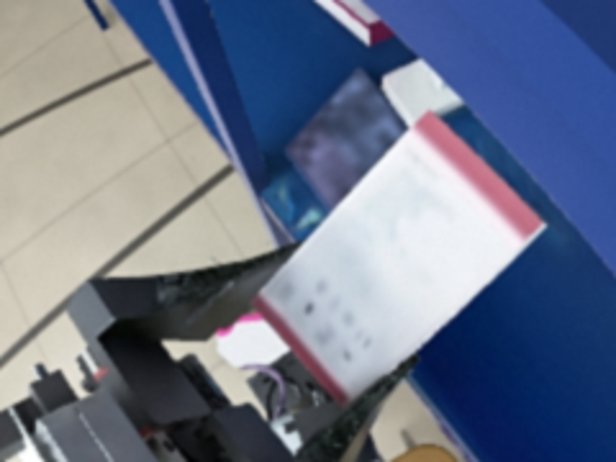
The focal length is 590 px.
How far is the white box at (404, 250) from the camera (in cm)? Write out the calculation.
Physical span ≈ 12.2 cm
Opposite edges: (298, 357), (490, 165)
Apparent span = √((490 − 298)² + (357 − 165)²) = 272 px
Depth = focal length × physical span / apparent span = 590 × 12.2 / 272 = 26.5 cm
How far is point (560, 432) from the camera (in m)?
0.661
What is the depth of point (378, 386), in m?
0.250
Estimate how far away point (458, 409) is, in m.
0.671
